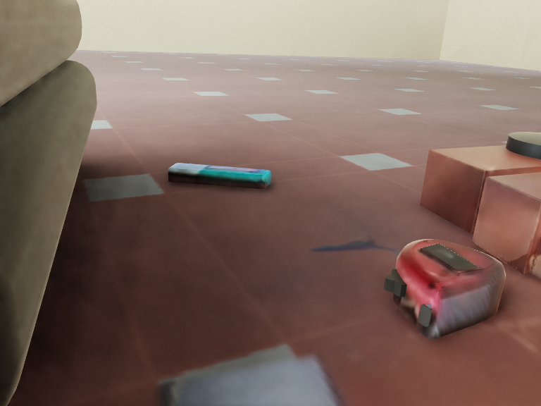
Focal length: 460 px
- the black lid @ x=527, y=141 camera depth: 42 cm
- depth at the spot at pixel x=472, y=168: 38 cm
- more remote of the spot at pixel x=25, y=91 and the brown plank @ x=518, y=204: The brown plank @ x=518, y=204
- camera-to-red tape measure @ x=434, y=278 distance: 25 cm
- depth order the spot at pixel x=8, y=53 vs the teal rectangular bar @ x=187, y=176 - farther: The teal rectangular bar @ x=187, y=176
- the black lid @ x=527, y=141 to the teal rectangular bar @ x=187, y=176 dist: 32 cm
